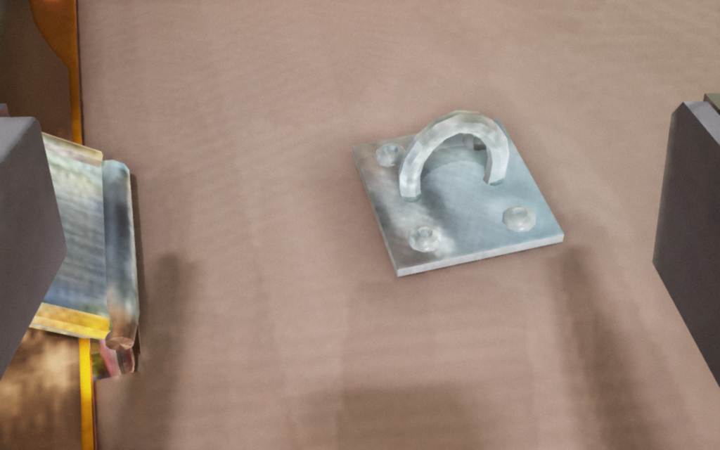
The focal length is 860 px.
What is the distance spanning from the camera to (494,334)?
0.128 metres

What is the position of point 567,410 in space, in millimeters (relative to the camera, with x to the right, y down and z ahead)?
(29, 25, 119)

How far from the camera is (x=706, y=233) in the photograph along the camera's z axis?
0.067m

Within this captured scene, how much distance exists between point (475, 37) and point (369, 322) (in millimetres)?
76

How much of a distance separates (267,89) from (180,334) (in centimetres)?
5.9

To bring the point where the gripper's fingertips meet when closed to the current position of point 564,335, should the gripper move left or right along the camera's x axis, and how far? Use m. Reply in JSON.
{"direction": "right", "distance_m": 0.031}

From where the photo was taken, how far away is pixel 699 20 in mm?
181

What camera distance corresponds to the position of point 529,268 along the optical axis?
0.446 feet

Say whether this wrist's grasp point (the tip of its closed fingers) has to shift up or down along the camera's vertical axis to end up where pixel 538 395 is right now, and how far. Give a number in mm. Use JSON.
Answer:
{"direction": "down", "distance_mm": 28}

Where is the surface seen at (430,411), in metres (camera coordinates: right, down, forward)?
(0.010, 0.026, 0.119)

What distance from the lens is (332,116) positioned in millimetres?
163

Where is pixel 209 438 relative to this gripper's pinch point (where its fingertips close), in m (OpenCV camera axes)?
(-0.020, 0.033, 0.040)

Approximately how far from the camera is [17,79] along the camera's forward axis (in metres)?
0.170

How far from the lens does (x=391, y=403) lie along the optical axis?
0.120 m

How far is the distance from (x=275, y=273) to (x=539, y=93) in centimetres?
6.5

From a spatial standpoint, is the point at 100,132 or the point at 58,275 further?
the point at 100,132

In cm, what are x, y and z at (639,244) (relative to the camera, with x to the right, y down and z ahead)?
(4.5, 0.3, 13.9)

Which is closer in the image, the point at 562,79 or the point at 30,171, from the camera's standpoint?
the point at 30,171

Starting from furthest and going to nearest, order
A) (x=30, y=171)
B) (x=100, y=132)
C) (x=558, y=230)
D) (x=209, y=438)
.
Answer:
(x=100, y=132)
(x=558, y=230)
(x=209, y=438)
(x=30, y=171)

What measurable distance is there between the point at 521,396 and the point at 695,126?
6.0cm

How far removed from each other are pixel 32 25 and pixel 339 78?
0.068 m

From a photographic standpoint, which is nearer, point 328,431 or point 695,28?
point 328,431

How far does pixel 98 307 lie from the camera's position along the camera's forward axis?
12.3cm

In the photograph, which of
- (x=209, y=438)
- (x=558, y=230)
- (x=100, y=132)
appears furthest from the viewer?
(x=100, y=132)

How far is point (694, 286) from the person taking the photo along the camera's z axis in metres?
0.070

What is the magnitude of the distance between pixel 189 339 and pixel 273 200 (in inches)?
1.20

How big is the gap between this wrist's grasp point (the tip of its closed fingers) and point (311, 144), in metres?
0.081
